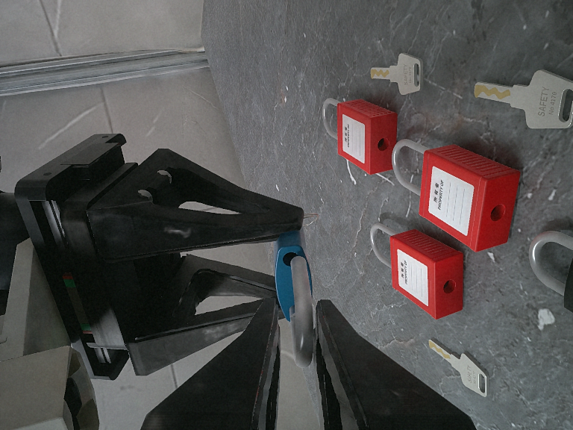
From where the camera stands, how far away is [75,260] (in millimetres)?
174

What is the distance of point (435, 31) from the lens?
236mm

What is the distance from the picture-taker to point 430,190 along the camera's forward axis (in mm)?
238

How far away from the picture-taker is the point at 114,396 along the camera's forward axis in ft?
2.203

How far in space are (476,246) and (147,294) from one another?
0.528 ft

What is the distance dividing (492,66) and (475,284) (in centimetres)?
11.8

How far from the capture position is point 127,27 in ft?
2.383

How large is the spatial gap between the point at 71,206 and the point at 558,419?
9.52 inches

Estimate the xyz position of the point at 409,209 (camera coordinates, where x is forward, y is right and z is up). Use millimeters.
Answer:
(298, 82, 4)

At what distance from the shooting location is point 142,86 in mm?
808

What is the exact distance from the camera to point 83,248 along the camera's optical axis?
171mm

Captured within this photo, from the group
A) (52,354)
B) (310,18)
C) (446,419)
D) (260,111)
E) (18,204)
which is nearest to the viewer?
(446,419)

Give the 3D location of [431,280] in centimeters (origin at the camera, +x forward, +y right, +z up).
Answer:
(25.6, 8.2, -3.7)

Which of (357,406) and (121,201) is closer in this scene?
(357,406)

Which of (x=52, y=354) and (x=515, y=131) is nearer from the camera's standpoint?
(x=52, y=354)

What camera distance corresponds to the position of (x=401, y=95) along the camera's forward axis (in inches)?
10.92

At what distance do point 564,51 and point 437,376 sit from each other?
0.226 metres
